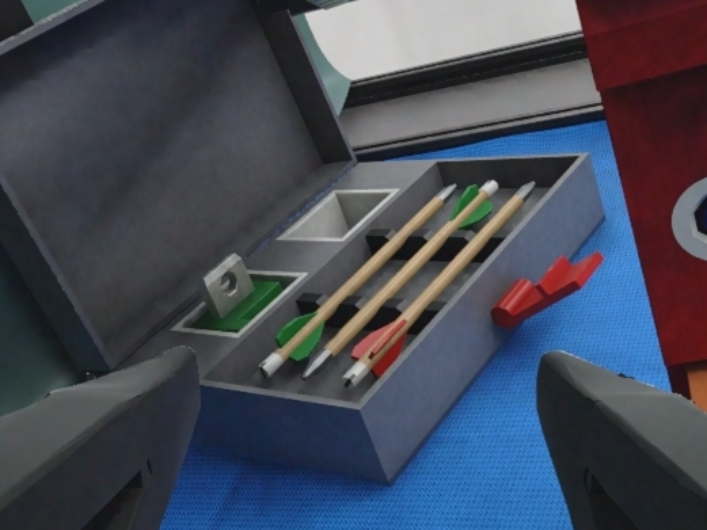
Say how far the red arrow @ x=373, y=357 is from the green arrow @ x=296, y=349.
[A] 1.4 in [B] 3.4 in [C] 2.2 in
[C]
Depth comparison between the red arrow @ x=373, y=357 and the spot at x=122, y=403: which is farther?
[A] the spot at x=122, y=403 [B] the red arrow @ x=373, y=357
[B]
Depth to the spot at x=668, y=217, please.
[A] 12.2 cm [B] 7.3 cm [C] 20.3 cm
[C]
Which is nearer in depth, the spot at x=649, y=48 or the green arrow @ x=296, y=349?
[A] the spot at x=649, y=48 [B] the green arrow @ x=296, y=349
[A]
